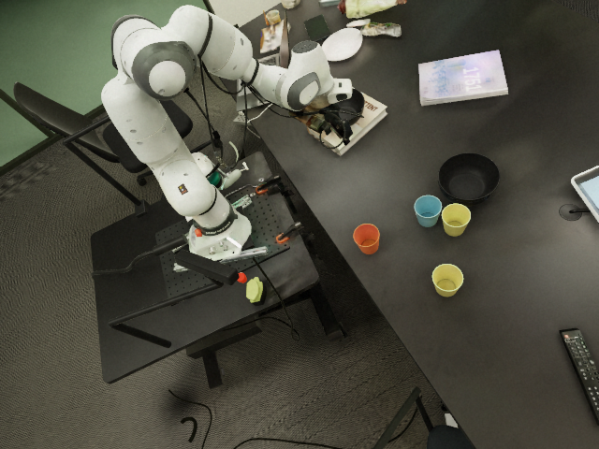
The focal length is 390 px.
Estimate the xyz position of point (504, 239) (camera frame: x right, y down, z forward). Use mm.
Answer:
(587, 44, 1111)

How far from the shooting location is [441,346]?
1.022 m

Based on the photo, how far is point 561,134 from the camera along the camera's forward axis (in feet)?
4.000

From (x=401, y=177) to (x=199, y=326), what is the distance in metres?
0.820

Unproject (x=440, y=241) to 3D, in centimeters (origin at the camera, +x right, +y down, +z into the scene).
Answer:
(42.2, 5.2, 115.9)

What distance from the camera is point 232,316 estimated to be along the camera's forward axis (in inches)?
47.45

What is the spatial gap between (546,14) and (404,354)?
1477mm

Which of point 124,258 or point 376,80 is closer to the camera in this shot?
point 124,258

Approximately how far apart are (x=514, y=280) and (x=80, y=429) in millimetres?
2116

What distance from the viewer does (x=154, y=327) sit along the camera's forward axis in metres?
1.258

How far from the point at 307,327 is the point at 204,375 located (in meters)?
0.566

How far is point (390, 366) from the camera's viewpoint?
5.613 ft

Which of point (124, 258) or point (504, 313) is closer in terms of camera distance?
point (504, 313)

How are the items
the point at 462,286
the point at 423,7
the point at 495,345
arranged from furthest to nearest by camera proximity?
the point at 423,7, the point at 462,286, the point at 495,345

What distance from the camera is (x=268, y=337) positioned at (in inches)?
75.81

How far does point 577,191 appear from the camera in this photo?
1087mm

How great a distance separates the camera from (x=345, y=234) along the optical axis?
1256 mm
